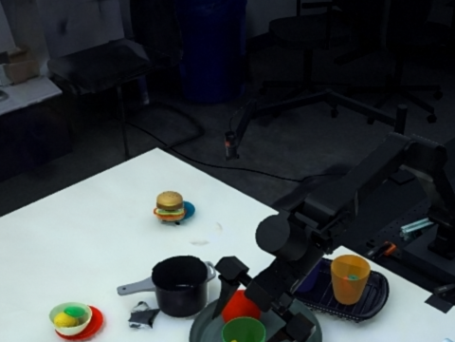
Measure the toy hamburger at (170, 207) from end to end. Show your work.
Real size ≈ 7.4 cm
Endpoints: (170, 190), (170, 221)
Apparent size = 221 - 190 = 31 px
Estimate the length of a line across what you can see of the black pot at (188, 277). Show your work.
Real size ≈ 11.1 cm
Endpoints: (158, 307), (175, 256)
Apparent size = sqrt((175 - 158)^2 + (307 - 256)^2) = 54 px
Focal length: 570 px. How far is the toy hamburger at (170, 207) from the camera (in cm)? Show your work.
Depth = focal length * real size / apparent size = 570 * 7.4 / 31 = 136.1 cm
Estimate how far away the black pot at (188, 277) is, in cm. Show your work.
Depth = focal length * real size / apparent size = 570 * 11.1 / 54 = 117.2 cm
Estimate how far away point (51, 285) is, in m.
1.269
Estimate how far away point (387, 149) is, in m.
0.940
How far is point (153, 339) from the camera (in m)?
1.129
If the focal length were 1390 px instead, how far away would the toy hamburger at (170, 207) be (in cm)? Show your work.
Depth = focal length * real size / apparent size = 1390 * 7.4 / 31 = 331.8 cm
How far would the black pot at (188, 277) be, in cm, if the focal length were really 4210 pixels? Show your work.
Depth = focal length * real size / apparent size = 4210 * 11.1 / 54 = 865.4 cm
